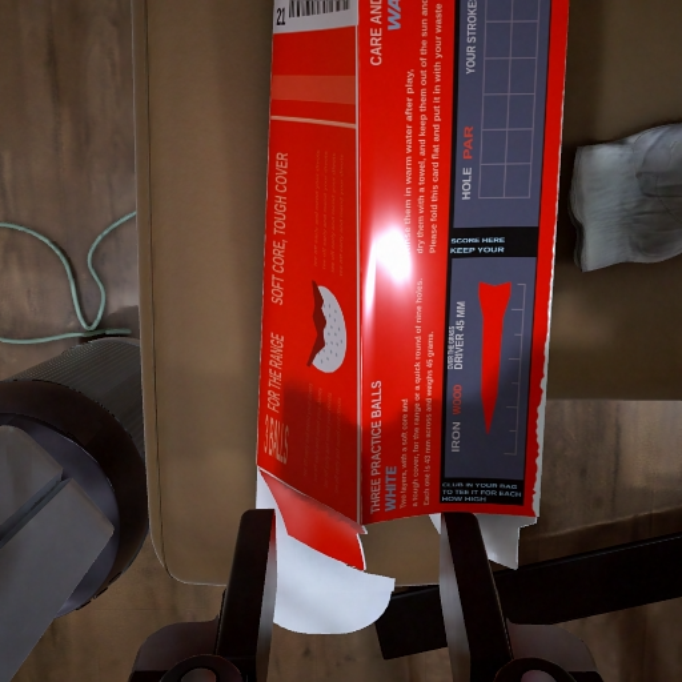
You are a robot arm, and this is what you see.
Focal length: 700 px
the point at column 127, row 512 depth (cm) = 60.0
the point at column 325, row 188 camera depth (cm) = 16.1
closer one (the point at column 672, row 541, the point at column 481, row 84) = point at column 481, row 84
